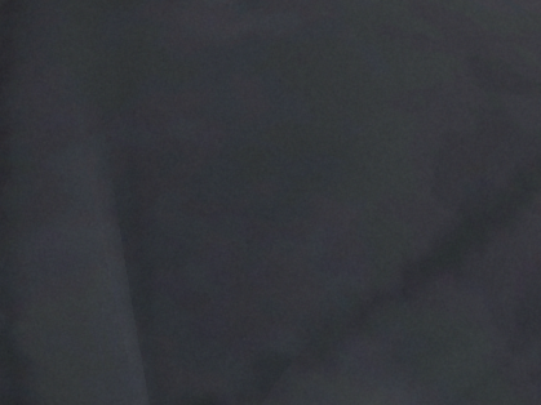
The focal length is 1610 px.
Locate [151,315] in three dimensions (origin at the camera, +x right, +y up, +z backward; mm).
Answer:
(-14, -13, -185)

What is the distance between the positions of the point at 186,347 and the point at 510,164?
0.149 feet

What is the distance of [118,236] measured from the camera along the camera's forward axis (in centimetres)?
18.9

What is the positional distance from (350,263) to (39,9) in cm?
5.9

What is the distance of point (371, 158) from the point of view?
190mm

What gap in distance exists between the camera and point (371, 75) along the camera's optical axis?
0.200 m

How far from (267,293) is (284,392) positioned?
0.45 inches

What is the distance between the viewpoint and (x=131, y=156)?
7.62 inches

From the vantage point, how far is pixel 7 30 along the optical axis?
0.690 ft

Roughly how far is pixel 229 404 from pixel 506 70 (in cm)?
6.1

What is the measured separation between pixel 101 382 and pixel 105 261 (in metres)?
0.014

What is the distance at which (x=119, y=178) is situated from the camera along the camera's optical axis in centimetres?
19.2

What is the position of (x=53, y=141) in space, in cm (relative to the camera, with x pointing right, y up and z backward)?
(-2.6, 0.8, -19.6)

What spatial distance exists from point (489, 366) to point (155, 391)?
3.8 centimetres

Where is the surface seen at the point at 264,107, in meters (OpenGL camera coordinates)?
(-0.001, 0.011, -0.195)

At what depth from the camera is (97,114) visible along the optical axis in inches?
7.81

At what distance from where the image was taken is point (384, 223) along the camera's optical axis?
0.607 ft

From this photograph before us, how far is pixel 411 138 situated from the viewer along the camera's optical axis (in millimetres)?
192
